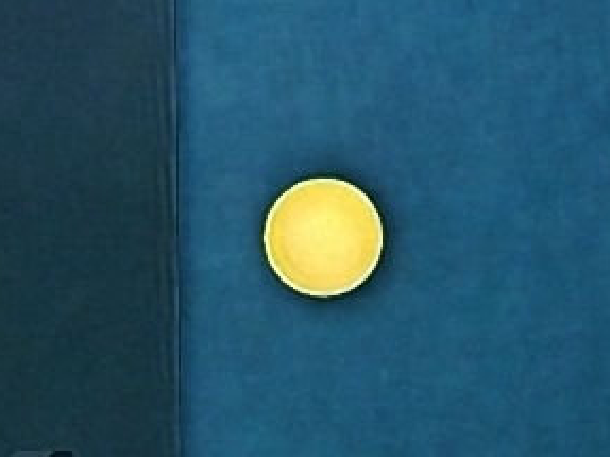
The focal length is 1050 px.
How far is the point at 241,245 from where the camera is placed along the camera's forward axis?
43.9 cm

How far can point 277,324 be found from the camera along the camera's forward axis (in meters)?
0.439

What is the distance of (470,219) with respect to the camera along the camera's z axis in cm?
43.2

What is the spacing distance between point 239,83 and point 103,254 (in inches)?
3.54

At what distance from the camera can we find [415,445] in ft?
1.433

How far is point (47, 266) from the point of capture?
1.447 ft

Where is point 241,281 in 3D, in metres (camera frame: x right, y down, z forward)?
(-0.026, 0.022, 0.439)

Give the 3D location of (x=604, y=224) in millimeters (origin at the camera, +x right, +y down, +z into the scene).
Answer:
(124, -2, 428)

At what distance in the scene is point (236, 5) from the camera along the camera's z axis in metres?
0.435

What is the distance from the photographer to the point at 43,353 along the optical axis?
0.443 metres

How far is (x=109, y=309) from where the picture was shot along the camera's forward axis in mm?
440

